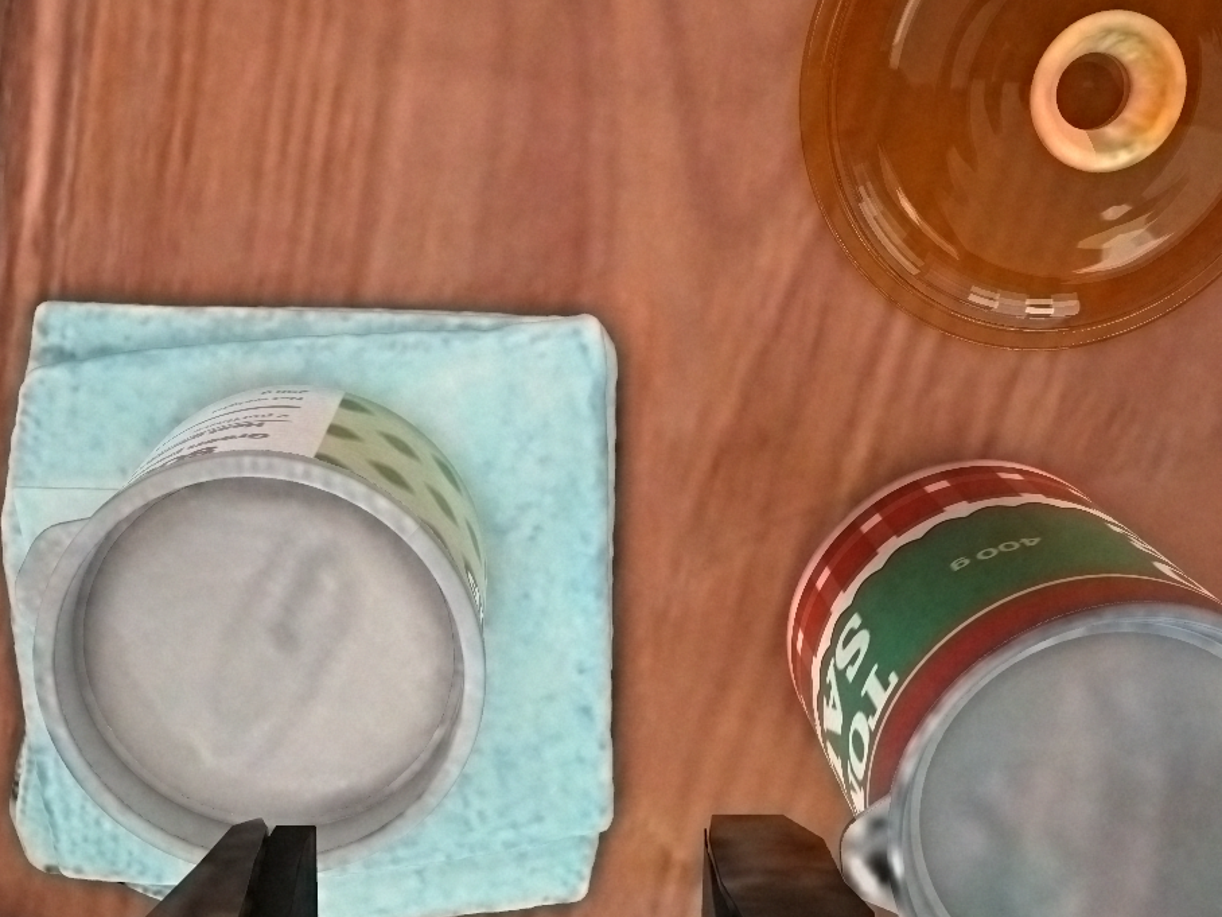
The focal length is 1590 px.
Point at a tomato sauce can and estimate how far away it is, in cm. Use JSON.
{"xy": [929, 560], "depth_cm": 25.5}
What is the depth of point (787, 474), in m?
0.29
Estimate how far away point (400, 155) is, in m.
0.28
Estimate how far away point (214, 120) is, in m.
0.27
